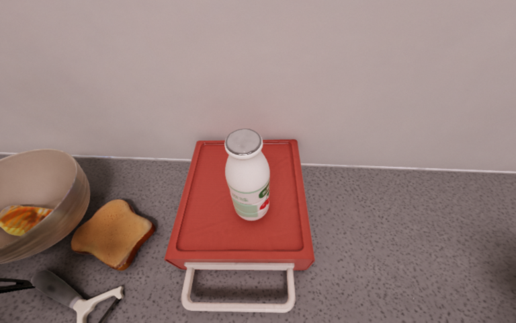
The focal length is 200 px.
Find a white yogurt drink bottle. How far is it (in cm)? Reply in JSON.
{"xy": [239, 166], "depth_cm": 19.7}
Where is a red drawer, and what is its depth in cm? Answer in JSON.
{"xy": [207, 196], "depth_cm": 31.4}
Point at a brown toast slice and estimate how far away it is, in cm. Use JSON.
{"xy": [117, 251], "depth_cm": 31.8}
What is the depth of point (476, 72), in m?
0.26
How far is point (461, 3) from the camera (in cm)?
20.7
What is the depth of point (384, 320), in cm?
27.4
